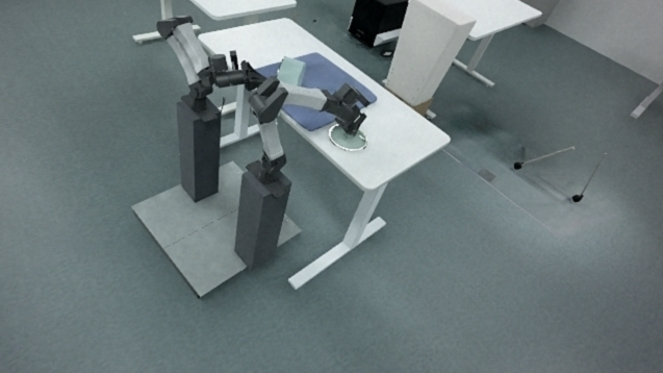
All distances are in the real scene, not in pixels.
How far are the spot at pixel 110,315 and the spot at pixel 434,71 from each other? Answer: Looks like 238 centimeters.
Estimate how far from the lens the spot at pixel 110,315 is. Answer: Approximately 165 centimeters.
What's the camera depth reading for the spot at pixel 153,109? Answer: 257 centimeters, roughly.
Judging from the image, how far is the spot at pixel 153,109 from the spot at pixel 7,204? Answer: The distance is about 101 centimeters.
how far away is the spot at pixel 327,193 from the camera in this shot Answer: Around 244 centimeters.
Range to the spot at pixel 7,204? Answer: Looks like 188 centimeters.
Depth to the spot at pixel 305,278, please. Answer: Around 195 centimeters.
